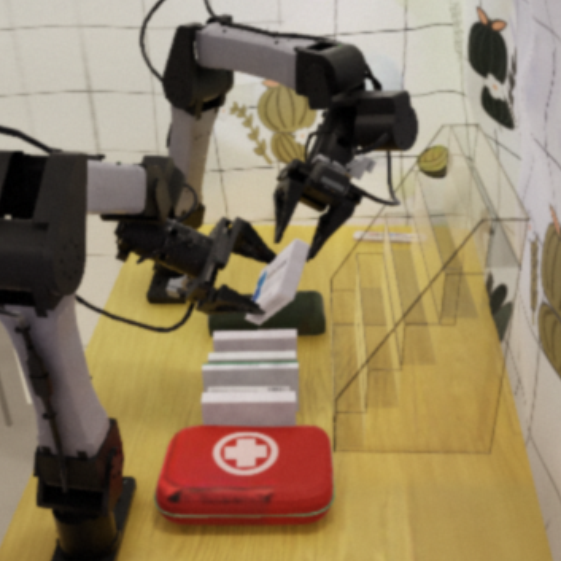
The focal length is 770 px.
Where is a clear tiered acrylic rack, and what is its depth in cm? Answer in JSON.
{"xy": [409, 359], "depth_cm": 92.3}
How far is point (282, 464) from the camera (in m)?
0.92
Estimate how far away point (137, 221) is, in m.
0.92
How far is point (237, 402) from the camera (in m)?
0.97
